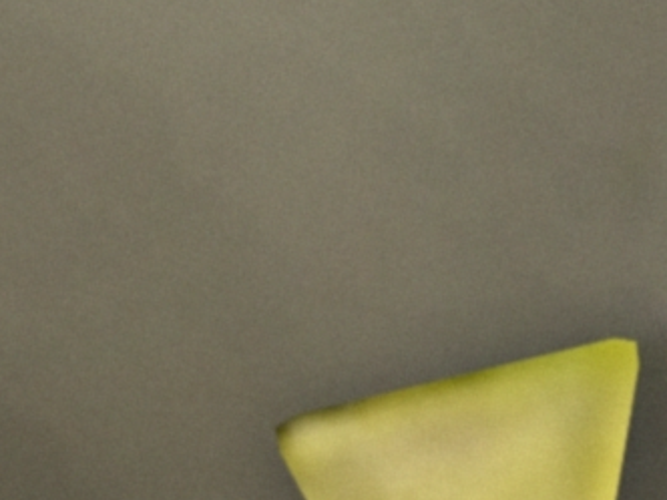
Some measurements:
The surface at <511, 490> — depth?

Roughly 4.7 inches.

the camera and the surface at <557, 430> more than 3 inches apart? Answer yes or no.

Yes.

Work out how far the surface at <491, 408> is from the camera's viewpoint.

Roughly 4.7 inches.

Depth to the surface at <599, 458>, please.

Roughly 4.7 inches.

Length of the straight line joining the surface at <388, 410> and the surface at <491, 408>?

Roughly 0.2 inches.

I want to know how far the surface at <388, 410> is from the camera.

Roughly 4.8 inches.

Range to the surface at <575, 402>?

Roughly 4.7 inches.

